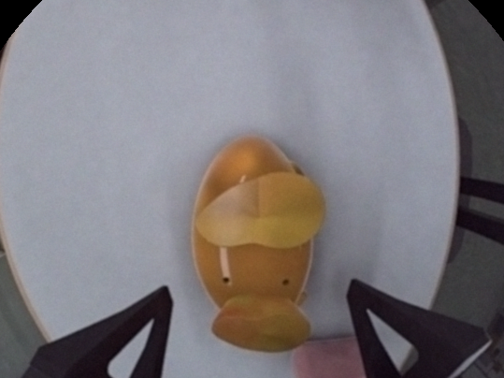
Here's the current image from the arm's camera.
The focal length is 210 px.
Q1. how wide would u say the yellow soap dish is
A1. 6.3cm

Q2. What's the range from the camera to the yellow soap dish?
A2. 7.6cm

